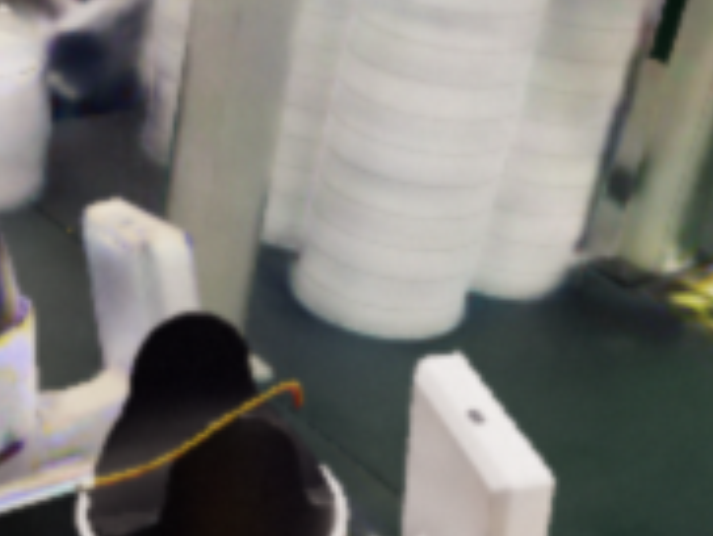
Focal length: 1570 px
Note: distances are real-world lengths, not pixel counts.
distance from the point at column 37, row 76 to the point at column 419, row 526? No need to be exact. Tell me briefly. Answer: ~50 cm
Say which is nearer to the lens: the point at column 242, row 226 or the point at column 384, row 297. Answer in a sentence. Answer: The point at column 242, row 226 is closer to the camera.
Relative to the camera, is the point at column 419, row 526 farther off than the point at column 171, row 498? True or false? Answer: True
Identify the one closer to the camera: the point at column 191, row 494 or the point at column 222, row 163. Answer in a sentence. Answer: The point at column 191, row 494 is in front.
